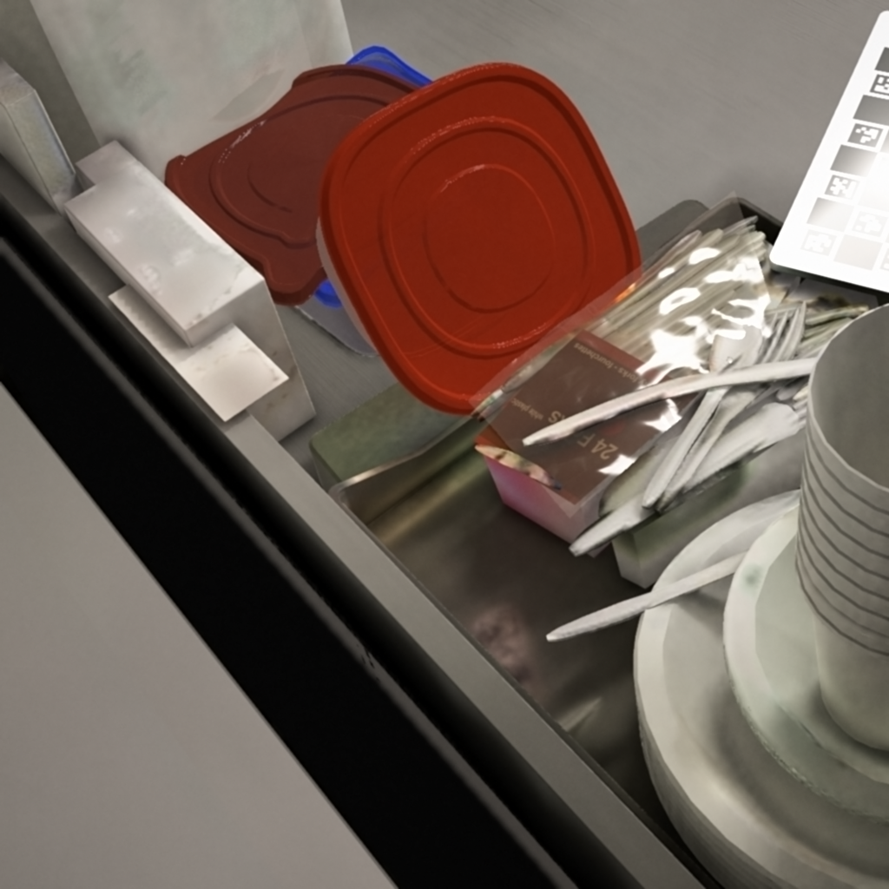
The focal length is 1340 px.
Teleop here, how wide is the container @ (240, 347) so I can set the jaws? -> about 67 millimetres
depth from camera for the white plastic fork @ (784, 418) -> about 624 millimetres
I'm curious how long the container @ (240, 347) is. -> about 201 millimetres
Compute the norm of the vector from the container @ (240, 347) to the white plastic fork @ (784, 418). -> about 279 millimetres
